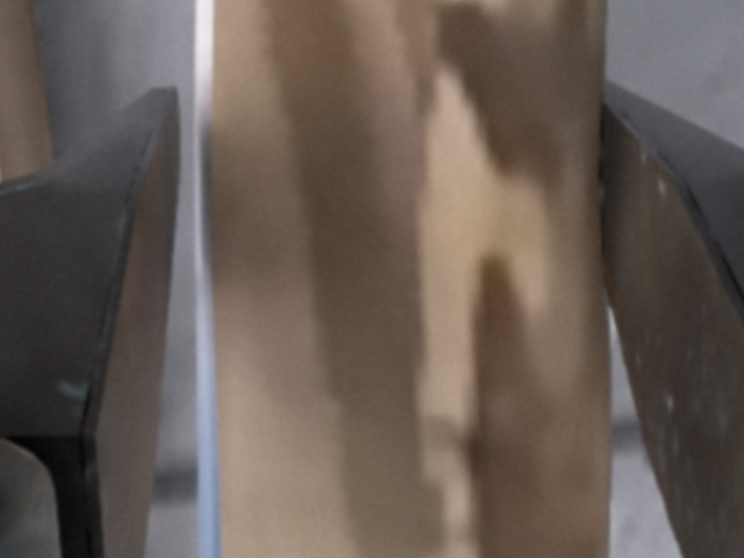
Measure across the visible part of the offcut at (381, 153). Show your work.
Physical size ~ 3.1 cm
Opposite edges: (194, 152), (601, 155)
Size in pixels = sqrt((601 - 194)**2 + (155 - 152)**2) = 407 px
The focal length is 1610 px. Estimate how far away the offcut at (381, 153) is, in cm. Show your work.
Distance = focal length * physical size / size in pixels = 1610 * 3.1 / 407 = 12.3 cm
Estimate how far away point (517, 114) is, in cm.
12.0
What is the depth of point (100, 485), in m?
0.078
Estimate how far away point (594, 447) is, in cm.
12.4
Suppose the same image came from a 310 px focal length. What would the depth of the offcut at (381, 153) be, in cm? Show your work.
Distance = focal length * physical size / size in pixels = 310 * 3.1 / 407 = 2.4 cm
